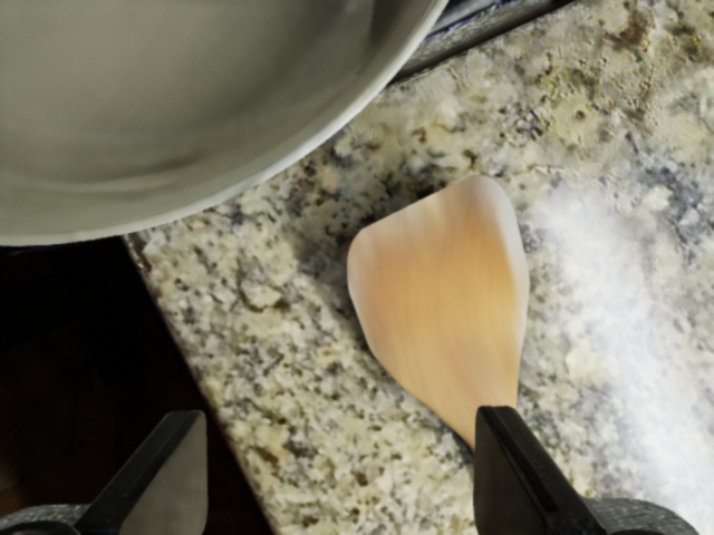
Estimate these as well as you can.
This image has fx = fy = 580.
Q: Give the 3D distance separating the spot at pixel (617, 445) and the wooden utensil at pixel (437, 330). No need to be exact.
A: 12 centimeters
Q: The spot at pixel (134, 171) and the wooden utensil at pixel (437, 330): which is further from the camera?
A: the wooden utensil at pixel (437, 330)
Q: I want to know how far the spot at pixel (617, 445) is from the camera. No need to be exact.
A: 31 centimeters
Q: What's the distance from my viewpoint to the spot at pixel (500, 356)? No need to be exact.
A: 29 centimeters
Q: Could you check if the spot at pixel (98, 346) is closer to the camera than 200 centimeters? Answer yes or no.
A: yes
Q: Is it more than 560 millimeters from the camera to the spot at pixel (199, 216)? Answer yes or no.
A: no
